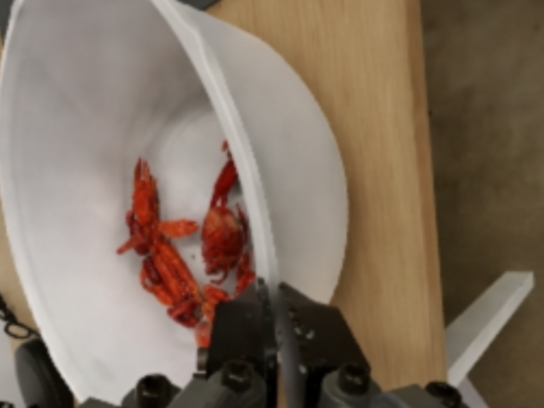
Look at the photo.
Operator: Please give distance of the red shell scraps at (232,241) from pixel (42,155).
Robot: 15.0 centimetres
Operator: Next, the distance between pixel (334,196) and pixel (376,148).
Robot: 3.5 centimetres
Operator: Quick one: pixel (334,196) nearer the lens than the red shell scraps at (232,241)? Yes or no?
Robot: Yes
